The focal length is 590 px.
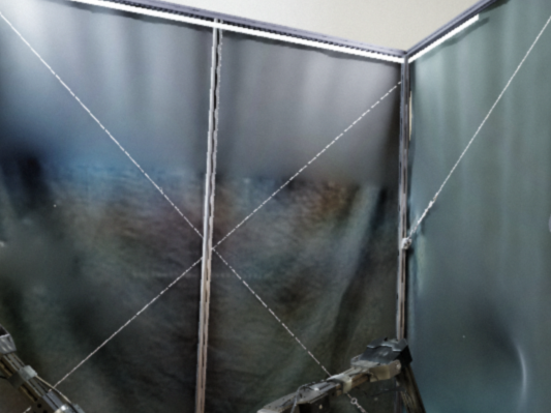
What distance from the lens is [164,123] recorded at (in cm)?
166.6

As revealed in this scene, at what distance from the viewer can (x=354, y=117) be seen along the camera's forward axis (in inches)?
71.74

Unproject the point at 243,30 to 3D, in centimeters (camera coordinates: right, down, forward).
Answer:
(-8.2, -49.2, 171.3)

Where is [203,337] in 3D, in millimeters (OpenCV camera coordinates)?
(-189, 356, 1619)

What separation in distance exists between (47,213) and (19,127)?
21.9 cm

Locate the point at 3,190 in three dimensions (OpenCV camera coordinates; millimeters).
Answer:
(-645, -34, 1547)

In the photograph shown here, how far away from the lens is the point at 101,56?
1.65m

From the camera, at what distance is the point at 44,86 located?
5.240ft

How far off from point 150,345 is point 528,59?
1.19 metres

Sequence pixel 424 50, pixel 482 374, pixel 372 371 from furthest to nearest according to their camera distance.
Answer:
pixel 424 50
pixel 482 374
pixel 372 371

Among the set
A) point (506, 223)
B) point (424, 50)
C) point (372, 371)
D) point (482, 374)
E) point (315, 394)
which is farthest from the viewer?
point (424, 50)

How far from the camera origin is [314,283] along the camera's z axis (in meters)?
1.74

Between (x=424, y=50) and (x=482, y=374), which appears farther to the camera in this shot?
(x=424, y=50)

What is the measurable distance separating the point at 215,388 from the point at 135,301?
1.048 ft

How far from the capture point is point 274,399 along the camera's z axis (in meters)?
1.67

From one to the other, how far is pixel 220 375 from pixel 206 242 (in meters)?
0.37

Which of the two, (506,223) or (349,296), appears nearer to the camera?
(506,223)

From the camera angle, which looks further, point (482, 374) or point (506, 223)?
point (482, 374)

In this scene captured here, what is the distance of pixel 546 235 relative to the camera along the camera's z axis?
1.19 m

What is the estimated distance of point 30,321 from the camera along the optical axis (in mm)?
1535

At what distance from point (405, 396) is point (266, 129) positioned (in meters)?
0.86

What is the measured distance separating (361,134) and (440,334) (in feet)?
2.17

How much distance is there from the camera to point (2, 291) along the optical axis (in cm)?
152.6
